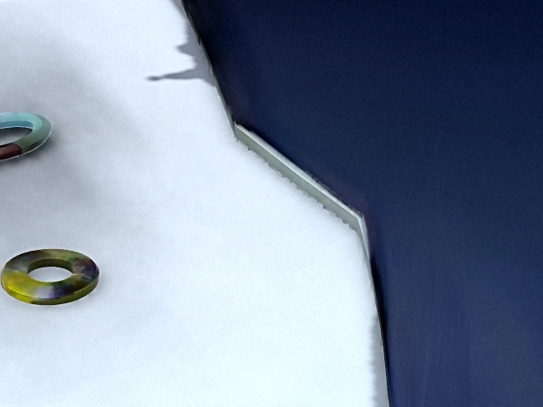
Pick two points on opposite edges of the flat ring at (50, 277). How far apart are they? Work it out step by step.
Actual size ≈ 3.6 cm
Edge pixels: (0, 277), (99, 277)
Size in the image = 99 - 0 = 99 px
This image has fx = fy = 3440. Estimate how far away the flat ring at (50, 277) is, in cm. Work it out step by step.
Depth = focal length · actual size / size in the image = 3440 · 3.6 / 99 = 125.1 cm
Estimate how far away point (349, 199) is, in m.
1.285
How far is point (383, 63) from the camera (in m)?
1.387
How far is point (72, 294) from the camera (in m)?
1.230
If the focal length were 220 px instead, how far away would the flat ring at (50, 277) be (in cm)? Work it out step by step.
Depth = focal length · actual size / size in the image = 220 · 3.6 / 99 = 8.0 cm
